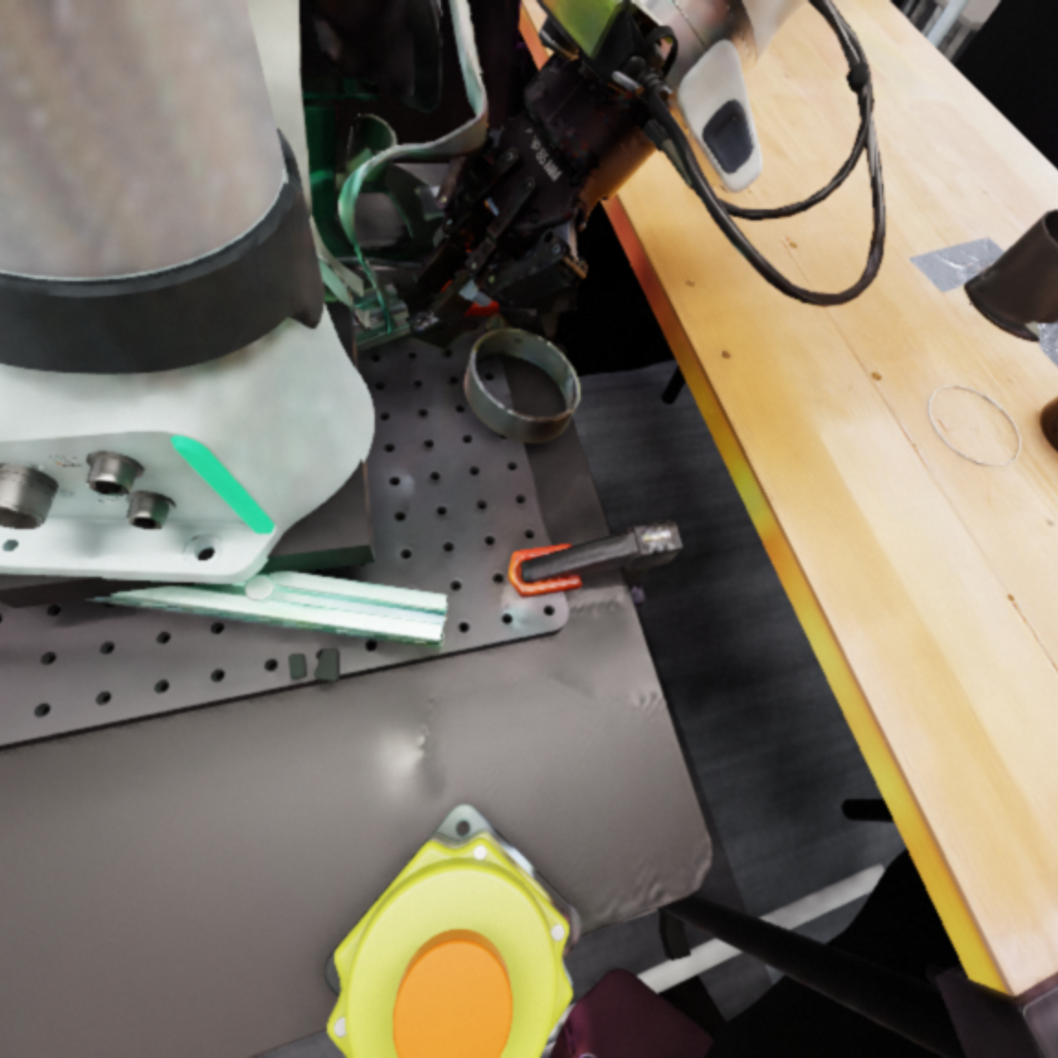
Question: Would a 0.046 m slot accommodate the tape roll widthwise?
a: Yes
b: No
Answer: b

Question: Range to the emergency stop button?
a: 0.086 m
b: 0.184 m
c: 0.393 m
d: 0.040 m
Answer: b

